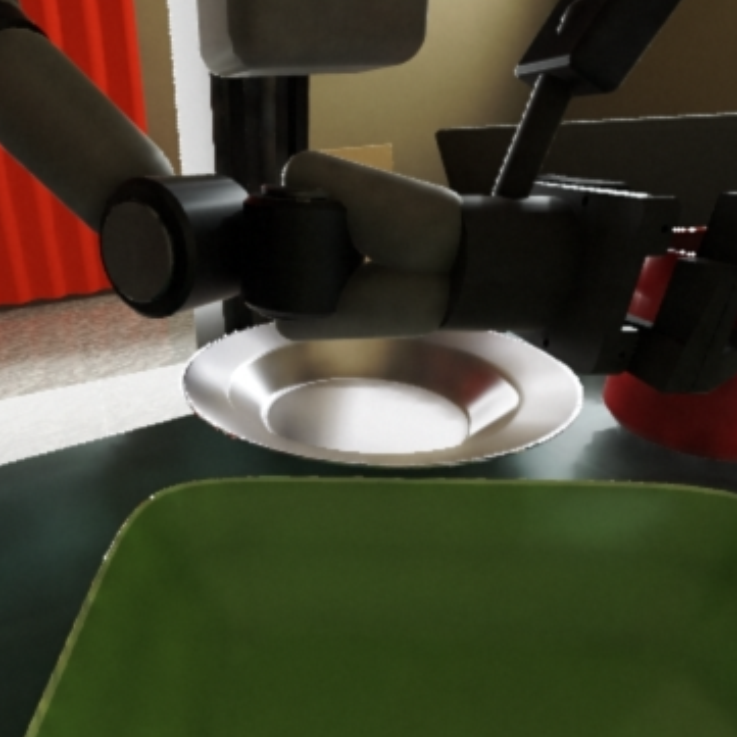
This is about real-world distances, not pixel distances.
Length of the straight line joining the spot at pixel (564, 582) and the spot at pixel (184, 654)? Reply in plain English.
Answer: It comes to 5.0 in.
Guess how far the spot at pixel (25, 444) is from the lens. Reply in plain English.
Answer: Looks like 59.5 in.
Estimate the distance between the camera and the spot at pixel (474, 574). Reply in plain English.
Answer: I'd estimate 8.0 in.
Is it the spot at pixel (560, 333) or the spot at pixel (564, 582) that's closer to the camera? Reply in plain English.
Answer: The spot at pixel (564, 582) is the nearer one.
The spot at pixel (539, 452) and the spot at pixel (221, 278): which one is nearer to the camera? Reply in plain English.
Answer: Looks like the spot at pixel (221, 278).
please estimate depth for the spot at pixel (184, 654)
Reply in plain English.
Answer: The depth is 6.2 in.
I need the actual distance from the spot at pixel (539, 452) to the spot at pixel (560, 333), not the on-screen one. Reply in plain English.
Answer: My estimate is 3.1 in.
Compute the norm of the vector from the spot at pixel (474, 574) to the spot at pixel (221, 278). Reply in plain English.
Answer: They're about 6.4 in apart.
